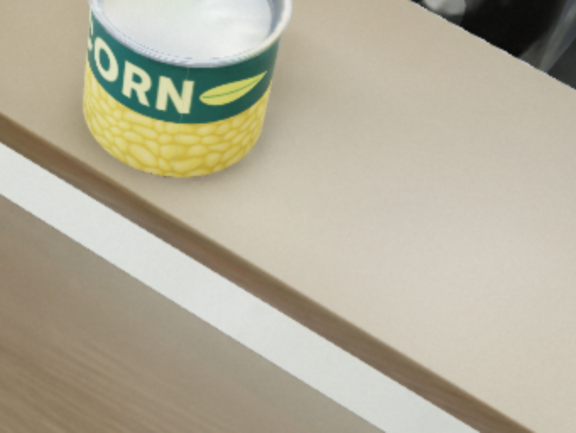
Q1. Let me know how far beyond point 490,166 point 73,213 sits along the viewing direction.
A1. 100.7 cm.

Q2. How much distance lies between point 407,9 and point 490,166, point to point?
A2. 8.2 cm.

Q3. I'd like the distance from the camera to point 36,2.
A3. 53.1 cm.

